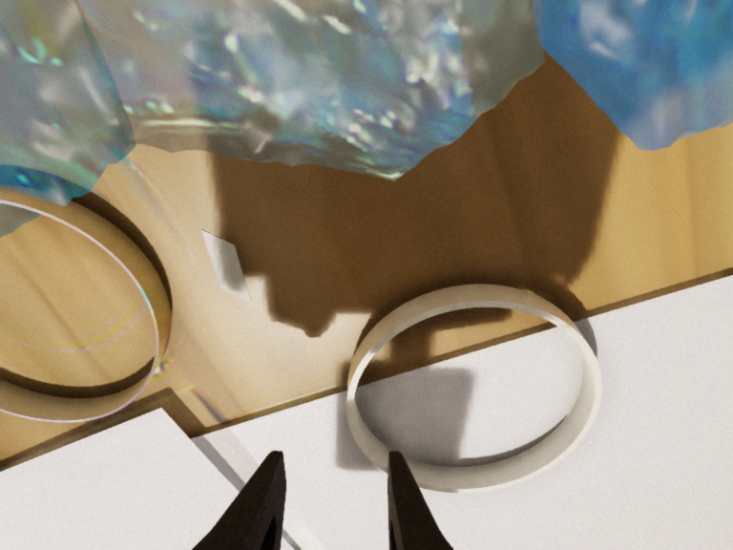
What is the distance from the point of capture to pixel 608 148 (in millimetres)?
129

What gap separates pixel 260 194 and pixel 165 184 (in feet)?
0.085

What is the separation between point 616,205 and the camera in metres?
0.137

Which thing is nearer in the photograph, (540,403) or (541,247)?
(541,247)

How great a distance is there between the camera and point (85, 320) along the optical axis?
0.508ft

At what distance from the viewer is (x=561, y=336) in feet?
0.507

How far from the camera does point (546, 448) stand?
172 mm

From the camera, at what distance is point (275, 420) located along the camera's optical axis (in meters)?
0.172

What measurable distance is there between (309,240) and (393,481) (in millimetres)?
69

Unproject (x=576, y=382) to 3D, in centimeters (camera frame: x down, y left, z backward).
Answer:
(3.6, -7.1, -16.3)

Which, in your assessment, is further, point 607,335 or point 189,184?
point 607,335

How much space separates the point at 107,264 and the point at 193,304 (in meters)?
0.027

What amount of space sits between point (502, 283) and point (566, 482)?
94mm

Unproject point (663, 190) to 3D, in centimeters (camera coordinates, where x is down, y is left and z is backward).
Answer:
(-2.3, -8.2, -13.5)

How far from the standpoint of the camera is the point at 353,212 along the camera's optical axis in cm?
13.8

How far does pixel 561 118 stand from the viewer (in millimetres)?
125

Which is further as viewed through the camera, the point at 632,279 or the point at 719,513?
the point at 719,513
